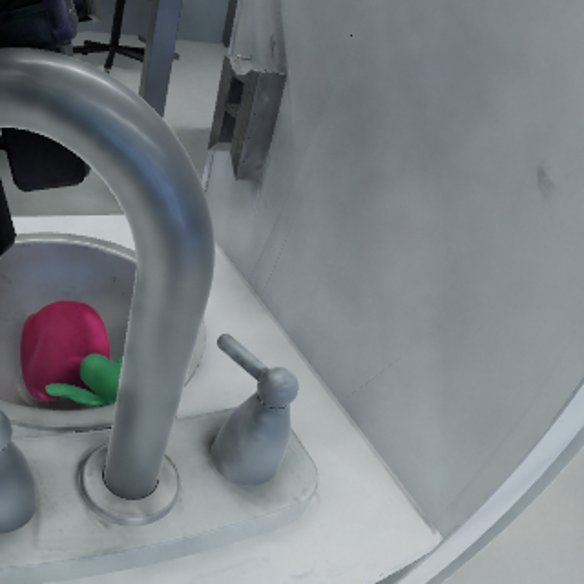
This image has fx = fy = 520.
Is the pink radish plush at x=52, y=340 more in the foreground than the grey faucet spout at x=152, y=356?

Nope.

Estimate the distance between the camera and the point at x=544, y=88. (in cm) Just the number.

15.9

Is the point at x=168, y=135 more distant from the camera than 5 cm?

Yep.

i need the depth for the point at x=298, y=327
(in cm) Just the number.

30.3

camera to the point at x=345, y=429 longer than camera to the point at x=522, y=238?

Yep.

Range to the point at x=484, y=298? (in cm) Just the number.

19.7

